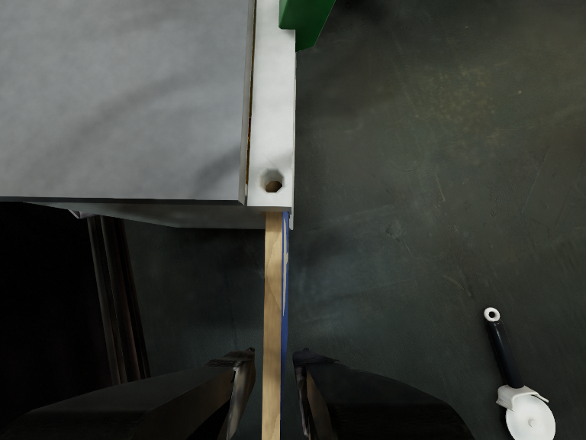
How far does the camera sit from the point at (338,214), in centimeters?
21.9cm.
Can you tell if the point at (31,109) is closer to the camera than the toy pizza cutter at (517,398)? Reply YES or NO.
YES.
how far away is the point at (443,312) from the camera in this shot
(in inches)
8.1in.
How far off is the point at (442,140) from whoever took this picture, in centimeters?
22.9cm.
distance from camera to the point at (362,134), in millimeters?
230mm.
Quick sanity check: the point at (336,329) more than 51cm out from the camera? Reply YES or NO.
NO.
